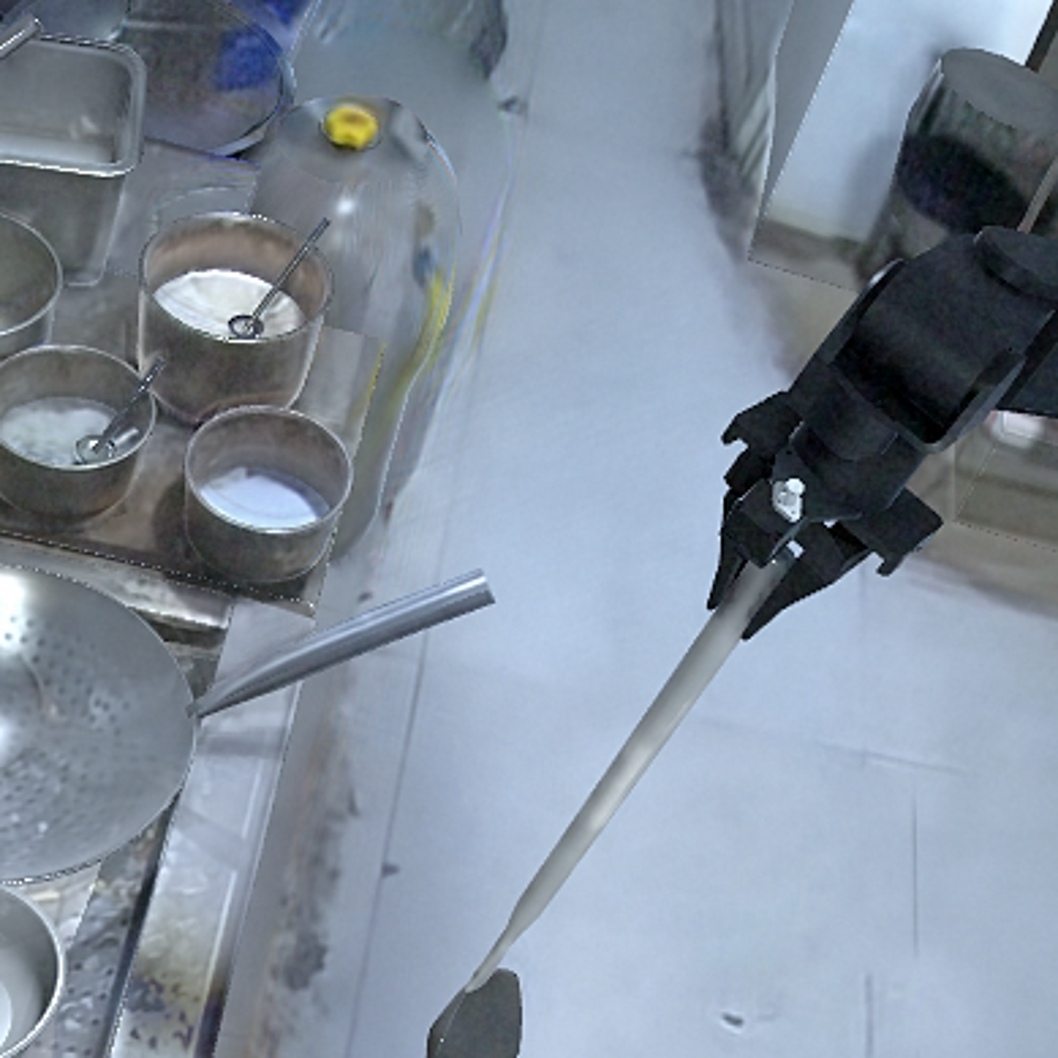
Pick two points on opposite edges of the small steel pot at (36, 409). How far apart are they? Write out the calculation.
Physical span ≈ 14.9 cm
Edges: (67, 342), (67, 519)
Apparent span = 519 − 342 = 177 px
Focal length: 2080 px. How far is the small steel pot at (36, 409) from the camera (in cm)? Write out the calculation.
Distance = focal length × physical span / apparent span = 2080 × 14.9 / 177 = 175.1 cm
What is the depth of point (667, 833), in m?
2.587
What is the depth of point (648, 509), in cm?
295.7
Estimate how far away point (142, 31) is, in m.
2.516
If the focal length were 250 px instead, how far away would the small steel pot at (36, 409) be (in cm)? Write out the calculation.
Distance = focal length × physical span / apparent span = 250 × 14.9 / 177 = 21.0 cm
